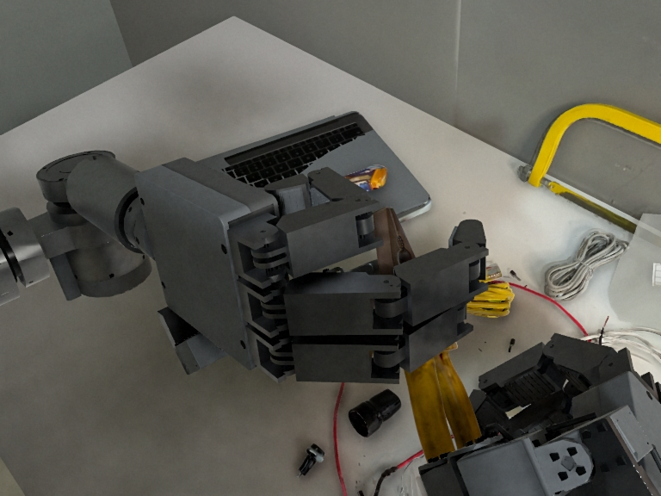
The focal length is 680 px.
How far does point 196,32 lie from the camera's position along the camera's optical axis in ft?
4.35

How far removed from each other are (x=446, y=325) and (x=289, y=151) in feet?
1.85

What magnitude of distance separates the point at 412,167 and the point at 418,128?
8.1cm

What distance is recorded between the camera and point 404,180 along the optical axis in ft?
2.70

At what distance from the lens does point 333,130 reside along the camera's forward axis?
909 mm

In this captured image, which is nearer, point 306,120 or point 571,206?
point 571,206

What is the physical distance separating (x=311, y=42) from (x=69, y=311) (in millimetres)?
563

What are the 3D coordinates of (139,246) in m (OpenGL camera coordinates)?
(-0.121, 0.001, -0.430)

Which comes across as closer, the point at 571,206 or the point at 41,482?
the point at 41,482

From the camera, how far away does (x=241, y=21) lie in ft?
3.81

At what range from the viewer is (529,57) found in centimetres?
76.3

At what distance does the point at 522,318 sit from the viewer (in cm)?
69.2

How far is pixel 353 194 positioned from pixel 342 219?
0.03 metres

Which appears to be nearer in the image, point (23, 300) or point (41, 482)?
point (41, 482)

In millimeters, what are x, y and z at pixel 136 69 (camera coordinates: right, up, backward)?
(-311, 286, -1086)

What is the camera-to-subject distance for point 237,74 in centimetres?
105.0

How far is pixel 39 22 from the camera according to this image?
1471 millimetres
